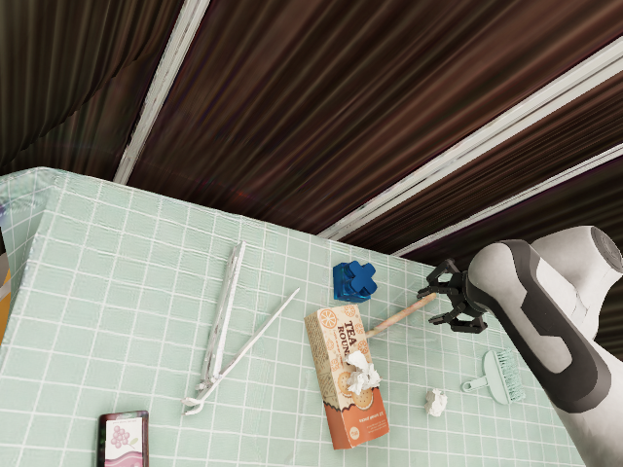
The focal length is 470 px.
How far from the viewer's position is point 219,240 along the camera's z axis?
2.675 feet

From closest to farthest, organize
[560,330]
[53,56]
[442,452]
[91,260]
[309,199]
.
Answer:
[560,330]
[53,56]
[91,260]
[442,452]
[309,199]

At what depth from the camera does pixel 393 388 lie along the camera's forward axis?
35.20 inches

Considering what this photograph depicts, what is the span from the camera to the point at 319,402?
80.5cm

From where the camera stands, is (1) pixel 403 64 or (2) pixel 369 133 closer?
(1) pixel 403 64

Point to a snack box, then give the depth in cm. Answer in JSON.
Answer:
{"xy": [369, 422], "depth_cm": 78.4}

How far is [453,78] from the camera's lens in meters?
0.70

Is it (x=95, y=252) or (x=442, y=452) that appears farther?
(x=442, y=452)

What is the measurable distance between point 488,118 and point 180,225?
1.716ft

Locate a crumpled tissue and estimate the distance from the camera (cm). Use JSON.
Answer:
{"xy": [436, 409], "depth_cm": 88.9}

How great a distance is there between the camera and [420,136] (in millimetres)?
810

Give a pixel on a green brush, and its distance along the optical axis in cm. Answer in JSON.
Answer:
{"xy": [493, 380], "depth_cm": 102.8}

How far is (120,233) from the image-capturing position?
73.2 cm

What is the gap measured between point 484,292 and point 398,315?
38.0 cm

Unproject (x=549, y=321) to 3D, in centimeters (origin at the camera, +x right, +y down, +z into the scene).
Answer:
(24.4, 9.0, 48.7)

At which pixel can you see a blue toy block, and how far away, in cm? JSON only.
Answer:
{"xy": [345, 282], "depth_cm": 87.9}

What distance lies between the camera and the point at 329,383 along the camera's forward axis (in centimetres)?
78.8

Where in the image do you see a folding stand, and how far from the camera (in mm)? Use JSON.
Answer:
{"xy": [209, 362], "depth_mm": 709}

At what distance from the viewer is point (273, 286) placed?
838mm

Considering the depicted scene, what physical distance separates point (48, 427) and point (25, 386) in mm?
59

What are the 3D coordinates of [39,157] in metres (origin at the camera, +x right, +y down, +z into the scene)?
(-0.520, -0.146, 0.908)

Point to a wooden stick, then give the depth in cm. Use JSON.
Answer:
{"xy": [372, 332], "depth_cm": 89.8}

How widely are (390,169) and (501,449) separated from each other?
62.2 cm
